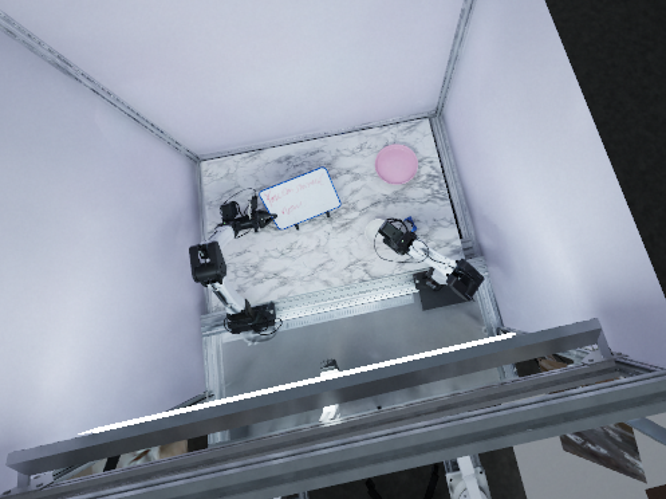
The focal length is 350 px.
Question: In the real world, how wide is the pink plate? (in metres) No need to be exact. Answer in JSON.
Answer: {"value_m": 0.2}

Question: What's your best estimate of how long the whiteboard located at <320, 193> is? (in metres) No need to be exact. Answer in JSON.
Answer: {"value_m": 0.3}

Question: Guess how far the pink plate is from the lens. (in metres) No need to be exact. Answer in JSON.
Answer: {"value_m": 1.6}

